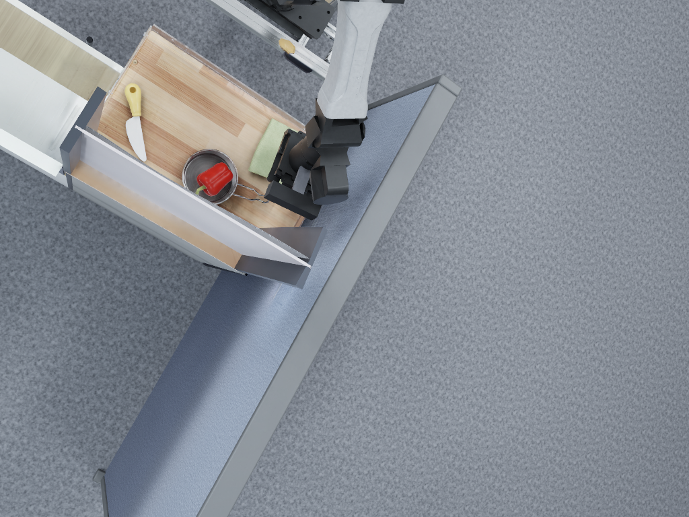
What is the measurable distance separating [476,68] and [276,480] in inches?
51.55

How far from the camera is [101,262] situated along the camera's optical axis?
1.86 m

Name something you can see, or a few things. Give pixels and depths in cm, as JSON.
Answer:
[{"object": "knife", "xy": [134, 136], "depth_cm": 128.8}, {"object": "red bell pepper", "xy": [216, 182], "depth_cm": 130.0}]

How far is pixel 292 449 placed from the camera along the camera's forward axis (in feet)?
6.71

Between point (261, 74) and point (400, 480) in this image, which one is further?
point (400, 480)

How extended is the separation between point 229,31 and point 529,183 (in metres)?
0.99

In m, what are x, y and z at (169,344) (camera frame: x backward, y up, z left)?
(-1.921, -0.221, 0.452)

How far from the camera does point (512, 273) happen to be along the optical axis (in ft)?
7.41

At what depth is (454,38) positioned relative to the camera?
216.0 centimetres

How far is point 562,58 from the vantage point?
2.29 metres

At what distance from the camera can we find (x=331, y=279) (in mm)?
1180

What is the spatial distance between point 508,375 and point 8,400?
1394 mm

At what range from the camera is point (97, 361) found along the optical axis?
1863mm

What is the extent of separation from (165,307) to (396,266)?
0.66 m

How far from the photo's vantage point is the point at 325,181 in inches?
45.10

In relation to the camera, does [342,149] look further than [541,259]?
No

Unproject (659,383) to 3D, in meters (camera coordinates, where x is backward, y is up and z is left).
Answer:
(-2.469, -0.414, -1.043)

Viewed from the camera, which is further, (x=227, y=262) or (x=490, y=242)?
(x=490, y=242)
